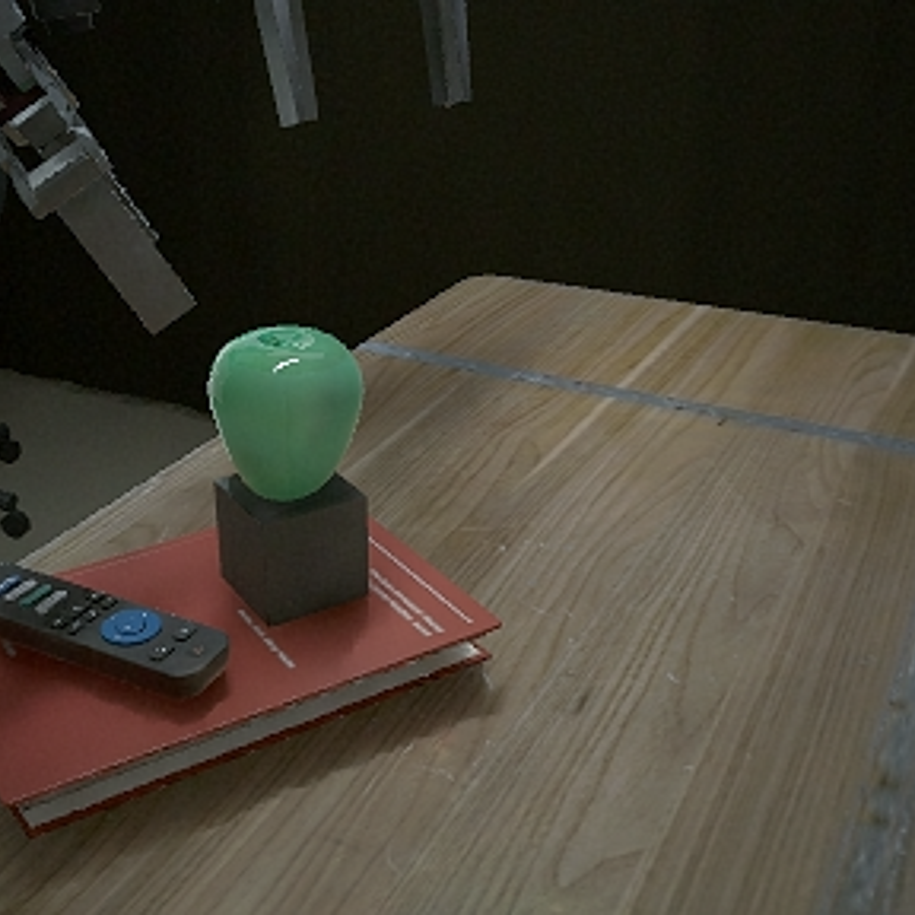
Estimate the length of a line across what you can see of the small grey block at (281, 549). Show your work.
Physical size ~ 7.3 cm
Edges: (219, 552), (368, 547)
Size in pixels = sqrt((368 - 219)**2 + (552 - 547)**2) = 149 px
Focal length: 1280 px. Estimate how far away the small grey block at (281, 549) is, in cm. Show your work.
Depth = focal length * physical size / size in pixels = 1280 * 7.3 / 149 = 62.7 cm
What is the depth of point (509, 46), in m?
2.326
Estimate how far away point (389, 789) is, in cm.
54.6
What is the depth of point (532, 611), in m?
0.669
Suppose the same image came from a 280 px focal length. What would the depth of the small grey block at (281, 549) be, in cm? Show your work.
Depth = focal length * physical size / size in pixels = 280 * 7.3 / 149 = 13.7 cm
